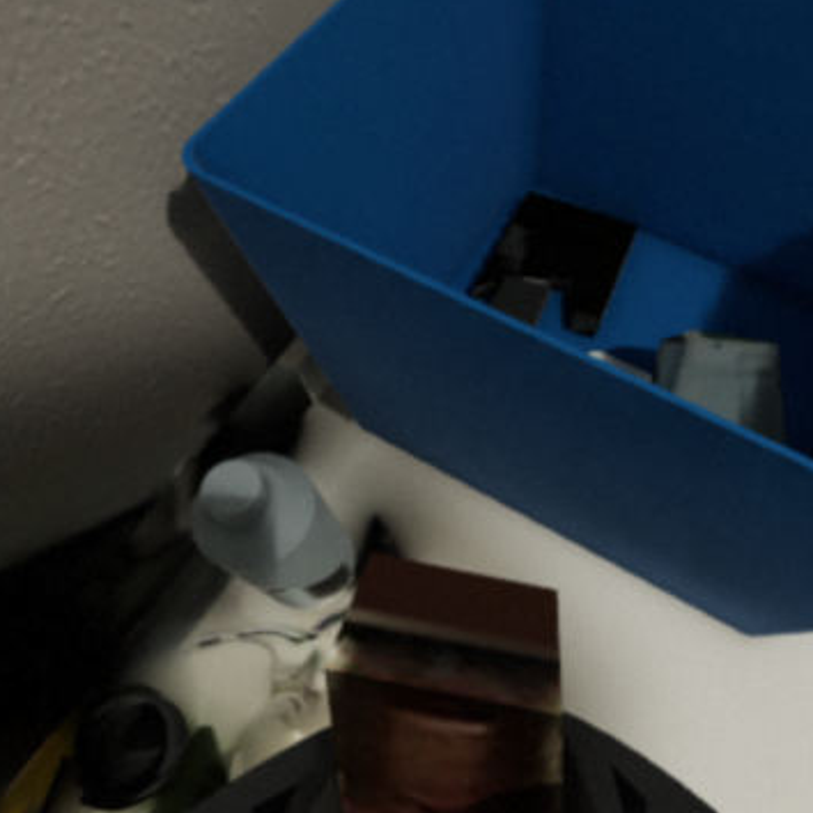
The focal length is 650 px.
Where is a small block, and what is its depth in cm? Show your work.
Position in the image: (448, 692)
Edge pixels: (326, 684), (559, 684)
Size in pixels = 559 - 326 = 233 px
Actual size ~ 2.9 cm
Depth = focal length * actual size / size in pixels = 650 * 2.9 / 233 = 8.1 cm
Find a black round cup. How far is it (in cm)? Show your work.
Position in the image: (127, 731)
Edge pixels: (112, 698), (144, 794)
Size in pixels = sqrt((144 - 112)**2 + (794 - 698)**2) = 101 px
Actual size ~ 5.7 cm
Depth = focal length * actual size / size in pixels = 650 * 5.7 / 101 = 36.7 cm
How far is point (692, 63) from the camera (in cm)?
43.9
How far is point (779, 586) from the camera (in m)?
0.315
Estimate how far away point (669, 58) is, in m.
0.444
